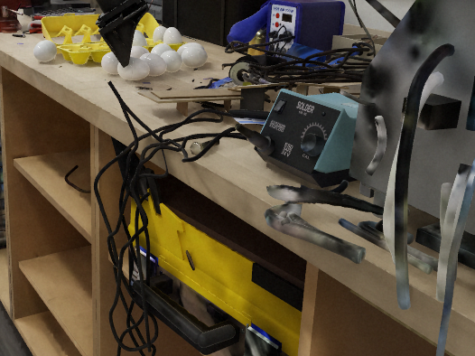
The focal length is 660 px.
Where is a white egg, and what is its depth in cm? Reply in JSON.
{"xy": [41, 51], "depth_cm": 140.8}
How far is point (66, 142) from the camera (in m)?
1.828
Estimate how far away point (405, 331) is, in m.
0.823
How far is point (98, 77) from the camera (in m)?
1.310
